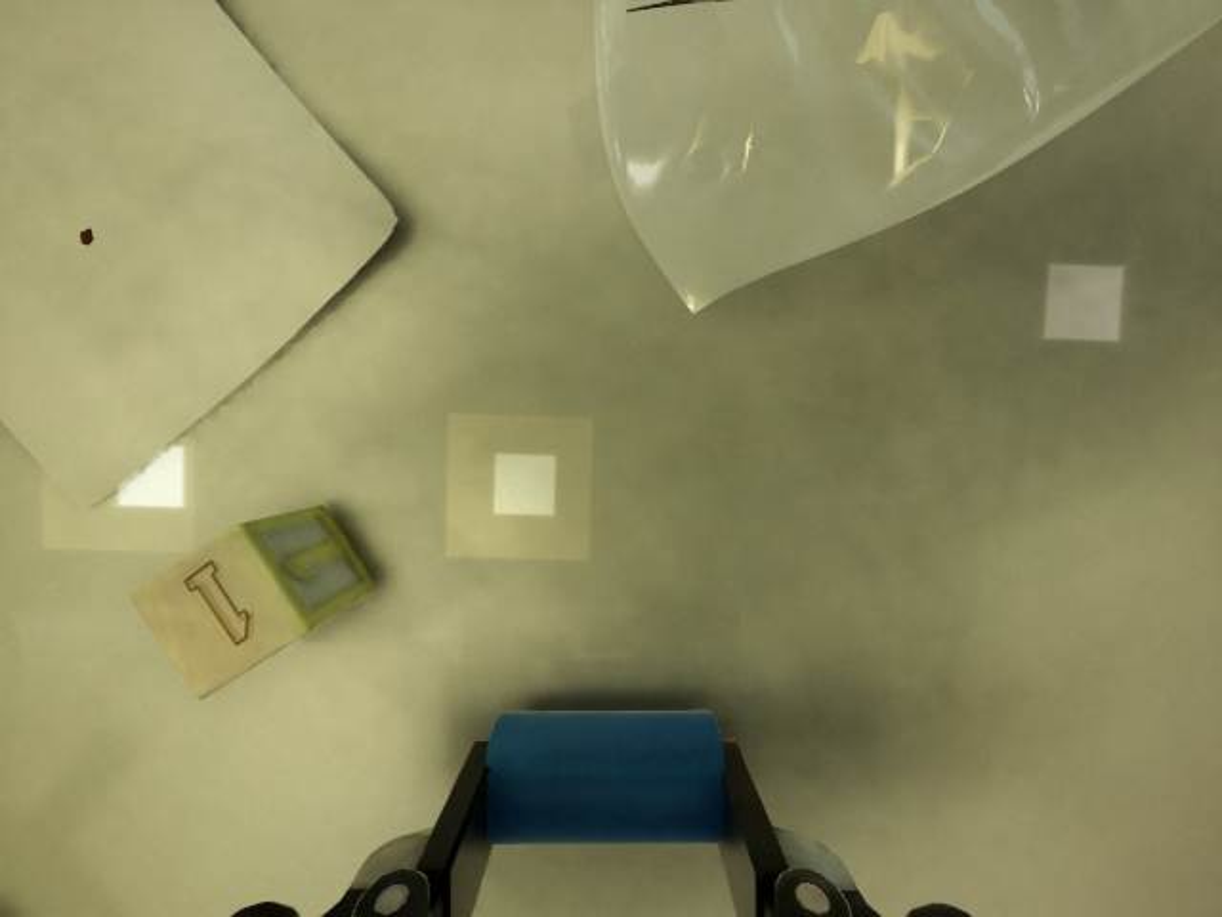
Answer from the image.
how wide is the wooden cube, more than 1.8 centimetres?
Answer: Yes
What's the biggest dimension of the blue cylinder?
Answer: 5.6 centimetres
